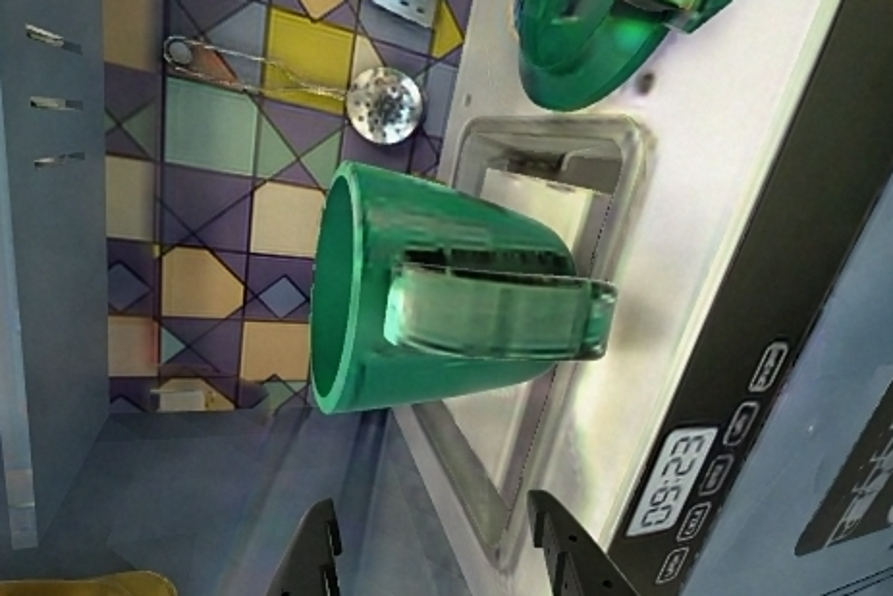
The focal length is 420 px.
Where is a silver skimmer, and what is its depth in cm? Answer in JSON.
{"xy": [396, 99], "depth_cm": 28.4}
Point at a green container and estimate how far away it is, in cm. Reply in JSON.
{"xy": [404, 326], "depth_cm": 11.8}
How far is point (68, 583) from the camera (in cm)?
15.6
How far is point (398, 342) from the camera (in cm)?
12.0
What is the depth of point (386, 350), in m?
0.13
